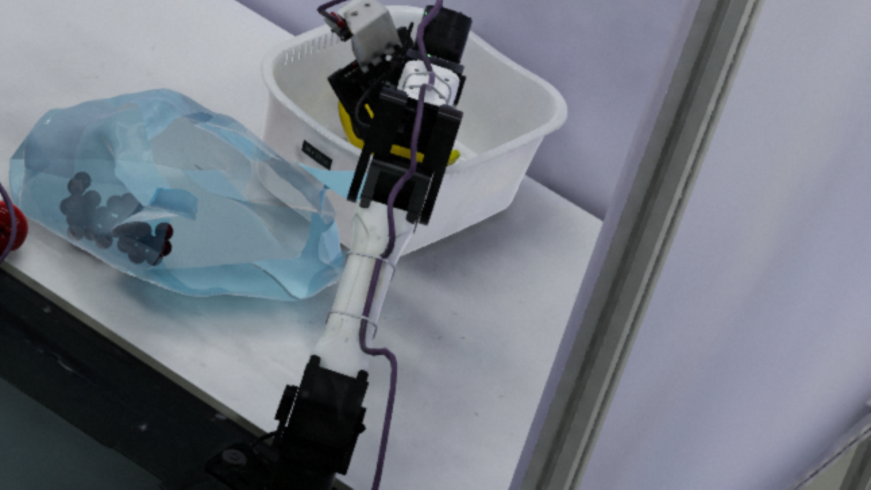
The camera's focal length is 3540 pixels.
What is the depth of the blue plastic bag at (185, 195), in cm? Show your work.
Real span: about 20.2 cm
Opposite edges: (147, 280), (222, 114)
Span in the image = sqrt((222 - 147)^2 + (280 - 114)^2) = 182 px
Depth = focal length * real span / span in the image = 3540 * 20.2 / 182 = 392.9 cm
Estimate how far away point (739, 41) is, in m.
2.934
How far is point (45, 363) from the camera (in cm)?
377.8
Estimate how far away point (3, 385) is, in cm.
372.9
